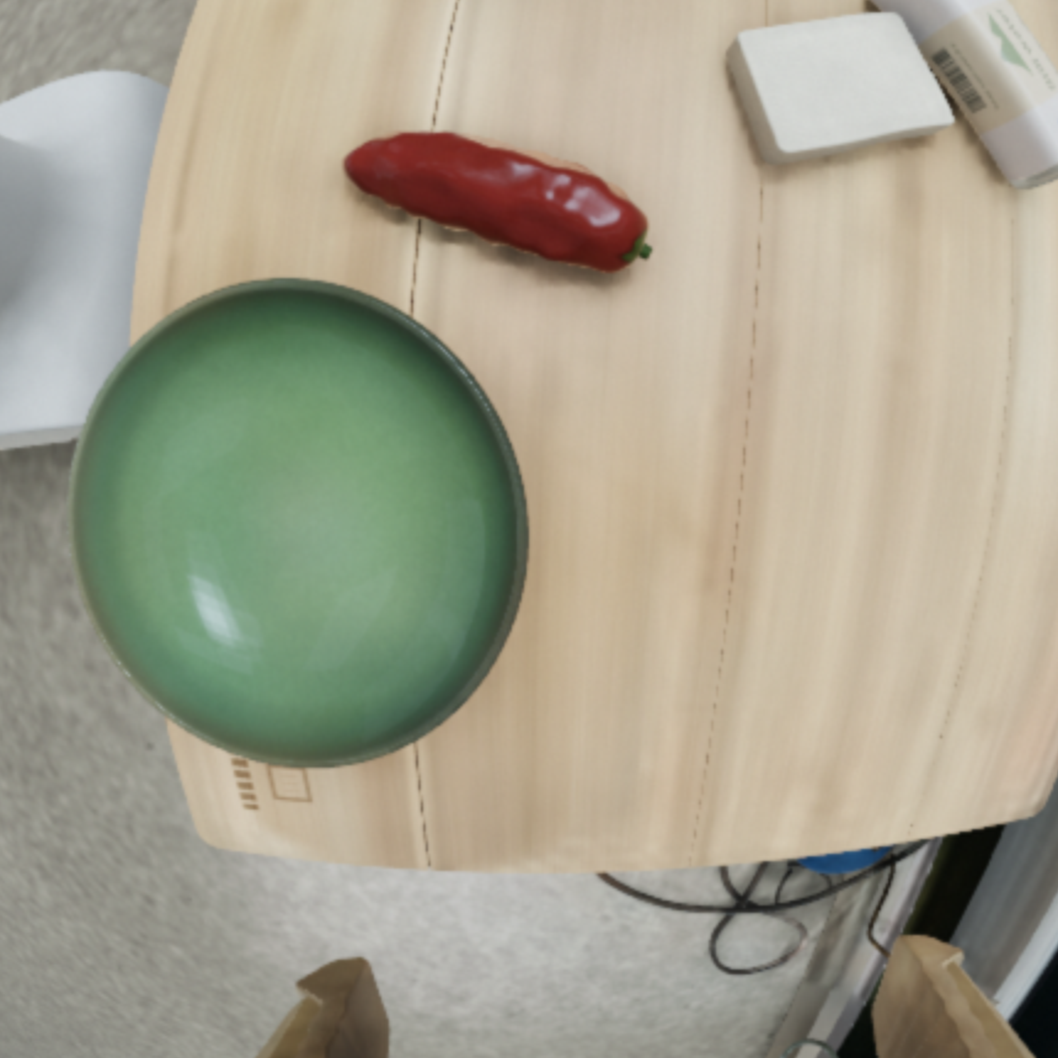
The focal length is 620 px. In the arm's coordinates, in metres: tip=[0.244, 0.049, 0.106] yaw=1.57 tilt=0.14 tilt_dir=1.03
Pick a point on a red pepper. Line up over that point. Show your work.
Red pepper: at (481, 175)
Going straight down, the gripper lands at: (564, 646)
Error right in the picture ≈ -0.034 m
Error up in the picture ≈ 0.210 m
Picture right, in the arm's axes = (cos(yaw), sin(yaw)) = (cos(1.57), sin(1.57)) = (0.001, 1.000)
Picture up, in the arm's axes = (-sin(yaw), cos(yaw)) = (-1.000, 0.001)
Move = error right × picture right + error up × picture up = -0.034 × (0.001, 1.000) + 0.210 × (-1.000, 0.001) = (-0.210, -0.034) m
Target = tip + move = (0.244, 0.049) + (-0.210, -0.034) = (0.034, 0.015) m
Distance to move = √((-0.210)² + (-0.034)²) = 0.213 m
Lined up before moving (within 0.02 m)? 0.213 ≥ 0.02, so no
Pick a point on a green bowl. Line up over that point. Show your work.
Green bowl: at (296, 537)
Going straight down, the gripper lands at: (564, 646)
Error right in the picture ≈ -0.123 m
Error up in the picture ≈ 0.061 m
Picture right, in the arm's axes = (cos(yaw), sin(yaw)) = (cos(1.57), sin(1.57)) = (0.001, 1.000)
Picture up, in the arm's axes = (-sin(yaw), cos(yaw)) = (-1.000, 0.001)
Move = error right × picture right + error up × picture up = -0.123 × (0.001, 1.000) + 0.061 × (-1.000, 0.001) = (-0.061, -0.123) m
Target = tip + move = (0.244, 0.049) + (-0.061, -0.123) = (0.183, -0.074) m
Distance to move = √((-0.061)² + (-0.123)²) = 0.137 m
Lined up before moving (within 0.02 m)? 0.137 ≥ 0.02, so no
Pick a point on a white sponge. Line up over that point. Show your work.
White sponge: at (864, 97)
Going straight down, the gripper lands at: (564, 646)
Error right in the picture ≈ 0.145 m
Error up in the picture ≈ 0.280 m
Picture right, in the arm's axes = (cos(yaw), sin(yaw)) = (cos(1.57), sin(1.57)) = (0.001, 1.000)
Picture up, in the arm's axes = (-sin(yaw), cos(yaw)) = (-1.000, 0.001)
Move = error right × picture right + error up × picture up = 0.145 × (0.001, 1.000) + 0.280 × (-1.000, 0.001) = (-0.280, 0.145) m
Target = tip + move = (0.244, 0.049) + (-0.280, 0.145) = (-0.036, 0.194) m
Distance to move = √((-0.280)² + 0.145²) = 0.315 m
Lined up before moving (within 0.02 m)? 0.315 ≥ 0.02, so no
